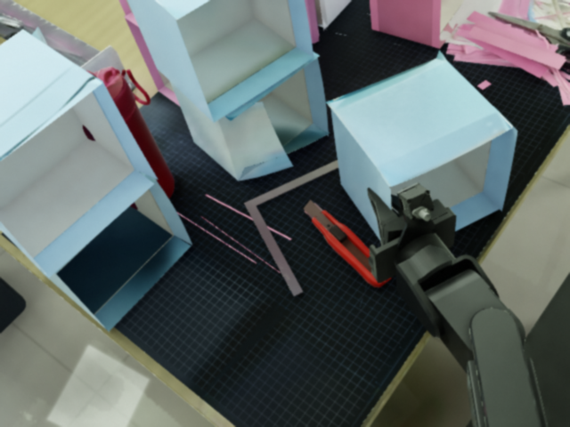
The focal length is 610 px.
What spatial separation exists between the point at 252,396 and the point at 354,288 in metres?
0.18

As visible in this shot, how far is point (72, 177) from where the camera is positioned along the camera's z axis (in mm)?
736

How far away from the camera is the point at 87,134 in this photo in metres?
0.76

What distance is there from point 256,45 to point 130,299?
14.89 inches

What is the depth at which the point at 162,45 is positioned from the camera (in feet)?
2.41

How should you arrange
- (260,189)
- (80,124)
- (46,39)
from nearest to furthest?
1. (80,124)
2. (260,189)
3. (46,39)

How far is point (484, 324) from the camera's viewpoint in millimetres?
570

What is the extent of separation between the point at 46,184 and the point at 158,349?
0.801 feet

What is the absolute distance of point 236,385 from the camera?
72.3 cm

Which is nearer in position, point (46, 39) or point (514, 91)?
point (514, 91)

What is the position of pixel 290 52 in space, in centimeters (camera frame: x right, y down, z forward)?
(0.8, -21.2, 80.1)

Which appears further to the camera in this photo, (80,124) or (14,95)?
(80,124)

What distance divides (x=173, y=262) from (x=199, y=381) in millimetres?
172

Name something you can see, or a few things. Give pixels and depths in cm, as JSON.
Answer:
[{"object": "pink offcut strip", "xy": [541, 57], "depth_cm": 91.4}, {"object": "light blue box", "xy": [47, 140], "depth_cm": 72.5}]

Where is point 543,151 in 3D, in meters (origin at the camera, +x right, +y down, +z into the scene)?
(0.357, -0.085, 0.842)

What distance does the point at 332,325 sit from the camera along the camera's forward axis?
747mm

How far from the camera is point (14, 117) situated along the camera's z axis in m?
0.57

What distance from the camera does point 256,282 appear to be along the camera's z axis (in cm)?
79.8
